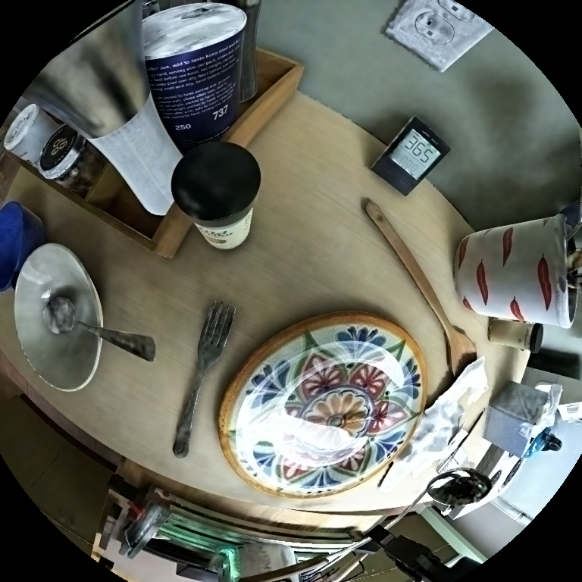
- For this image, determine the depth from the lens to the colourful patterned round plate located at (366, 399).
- 0.246 m
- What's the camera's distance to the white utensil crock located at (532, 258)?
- 0.150 m
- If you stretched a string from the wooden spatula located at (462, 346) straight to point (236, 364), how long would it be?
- 0.328 m
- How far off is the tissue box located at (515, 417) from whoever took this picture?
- 0.250 m
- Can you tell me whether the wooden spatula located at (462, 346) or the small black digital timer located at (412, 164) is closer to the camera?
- the small black digital timer
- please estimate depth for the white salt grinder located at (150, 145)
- 0.102 m
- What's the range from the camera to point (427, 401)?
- 0.279 m
